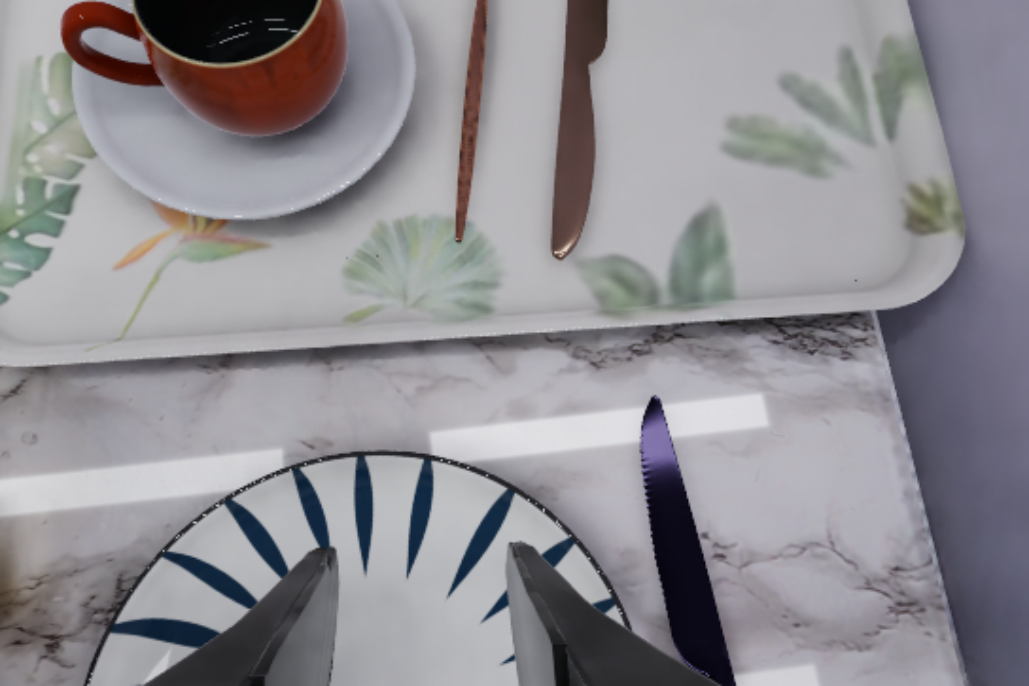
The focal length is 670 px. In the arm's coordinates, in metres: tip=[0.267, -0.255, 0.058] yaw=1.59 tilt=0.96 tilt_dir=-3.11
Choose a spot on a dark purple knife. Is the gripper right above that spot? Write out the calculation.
Dark purple knife: pixel (681, 558)
Spot straight below the gripper: (437, 523)
Error right in the image ≈ 0.101 m
Error up in the image ≈ -0.018 m
Image right, in the arm's axes = (cos(yaw), sin(yaw)) = (cos(1.59), sin(1.59)) = (-0.019, 1.000)
Image up, in the arm's axes = (-sin(yaw), cos(yaw)) = (-1.000, -0.019)
Move = error right × image right + error up × image up = 0.101 × (-0.019, 1.000) + (-0.018) × (-1.000, -0.019) = (0.016, 0.101) m
Target = tip + move = (0.267, -0.255) + (0.016, 0.101) = (0.283, -0.154) m
Distance to move = √(0.016² + 0.101²) = 0.102 m
Lined up (within 0.02 m)? 0.102 ≥ 0.02, so no
